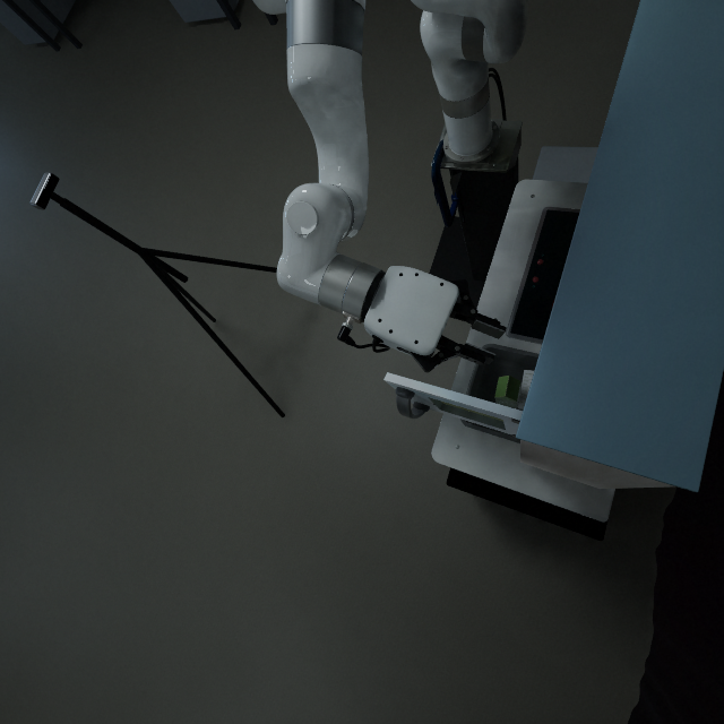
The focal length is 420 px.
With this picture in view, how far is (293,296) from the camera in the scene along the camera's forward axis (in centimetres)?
196.2

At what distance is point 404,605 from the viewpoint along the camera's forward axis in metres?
1.430

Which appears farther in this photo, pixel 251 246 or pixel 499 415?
pixel 251 246

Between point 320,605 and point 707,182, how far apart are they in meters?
1.632

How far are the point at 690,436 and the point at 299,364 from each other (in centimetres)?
162.4

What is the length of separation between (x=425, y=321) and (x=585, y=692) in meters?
1.344

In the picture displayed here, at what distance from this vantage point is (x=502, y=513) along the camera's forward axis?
4.615ft

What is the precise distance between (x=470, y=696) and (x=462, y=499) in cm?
58.2

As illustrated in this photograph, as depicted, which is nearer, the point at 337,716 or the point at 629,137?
the point at 629,137

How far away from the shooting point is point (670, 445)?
1.021 feet

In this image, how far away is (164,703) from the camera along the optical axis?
1624mm

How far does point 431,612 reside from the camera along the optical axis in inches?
54.97

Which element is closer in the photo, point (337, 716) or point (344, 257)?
point (344, 257)

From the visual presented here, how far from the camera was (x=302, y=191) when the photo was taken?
0.482 meters

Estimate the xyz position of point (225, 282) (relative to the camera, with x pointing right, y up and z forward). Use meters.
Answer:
(-0.699, 0.409, 2.136)

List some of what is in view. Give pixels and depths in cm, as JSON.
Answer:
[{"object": "microwave door", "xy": [489, 413], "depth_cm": 38.3}]

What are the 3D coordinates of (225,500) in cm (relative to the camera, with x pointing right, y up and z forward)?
(-58.3, -59.3, 178.2)

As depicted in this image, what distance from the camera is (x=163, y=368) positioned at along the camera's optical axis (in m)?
2.117
